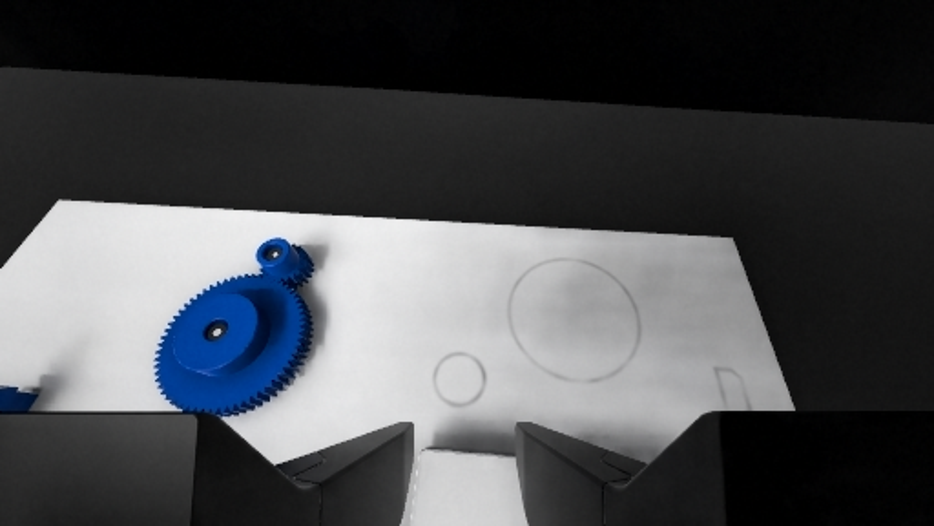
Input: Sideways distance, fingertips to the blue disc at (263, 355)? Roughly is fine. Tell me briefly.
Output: Around 3 inches left.
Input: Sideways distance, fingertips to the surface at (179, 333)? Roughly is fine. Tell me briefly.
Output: Around 5 inches left.
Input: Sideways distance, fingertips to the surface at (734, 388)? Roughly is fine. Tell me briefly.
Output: Around 5 inches right.
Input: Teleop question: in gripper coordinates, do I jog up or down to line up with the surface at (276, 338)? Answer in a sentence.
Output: It's up.
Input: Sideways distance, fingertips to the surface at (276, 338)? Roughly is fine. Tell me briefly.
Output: Around 3 inches left.
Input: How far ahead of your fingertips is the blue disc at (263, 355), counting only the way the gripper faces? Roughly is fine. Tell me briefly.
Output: 2 inches from the fingertips.
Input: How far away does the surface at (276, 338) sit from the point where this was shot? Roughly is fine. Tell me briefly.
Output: Approximately 6 inches.
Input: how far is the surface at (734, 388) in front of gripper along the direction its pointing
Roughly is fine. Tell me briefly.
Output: The surface at (734, 388): 2 inches.
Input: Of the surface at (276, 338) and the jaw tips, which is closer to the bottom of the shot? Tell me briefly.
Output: The jaw tips are nearer the bottom of the shot than the surface at (276, 338).
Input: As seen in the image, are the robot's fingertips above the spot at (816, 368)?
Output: No.
